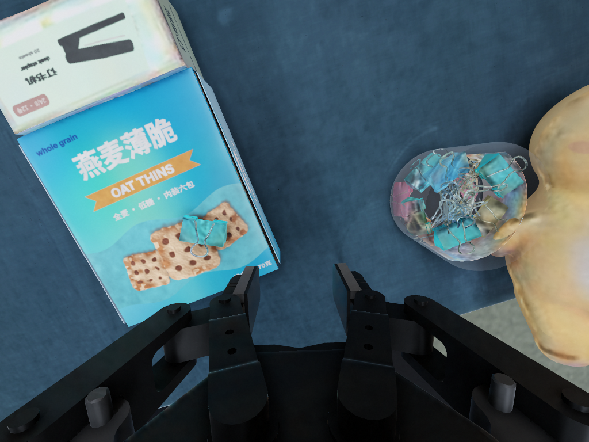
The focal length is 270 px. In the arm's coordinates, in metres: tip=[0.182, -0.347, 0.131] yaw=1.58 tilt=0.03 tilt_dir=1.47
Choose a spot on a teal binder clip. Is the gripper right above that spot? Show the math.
Teal binder clip: at (445, 243)
Where the gripper would land: (290, 232)
Gap right in the image: about 0.125 m
Gap up in the image: about 0.000 m
Image right, in the arm's axes = (cos(yaw), sin(yaw)) = (cos(1.58), sin(1.58)) = (-0.009, 1.000)
Image up, in the arm's axes = (-sin(yaw), cos(yaw)) = (-1.000, -0.009)
Move = gap right * image right + gap up * image up = 0.125 * (-0.009, 1.000) + 0.000 * (-1.000, -0.009) = (-0.001, 0.125) m
Target = tip + move = (0.182, -0.347) + (-0.001, 0.125) = (0.181, -0.222) m
Distance to move = sqrt((-0.001)^2 + 0.125^2) = 0.125 m
Lined up (within 0.02 m)? 0.125 >= 0.02, so no
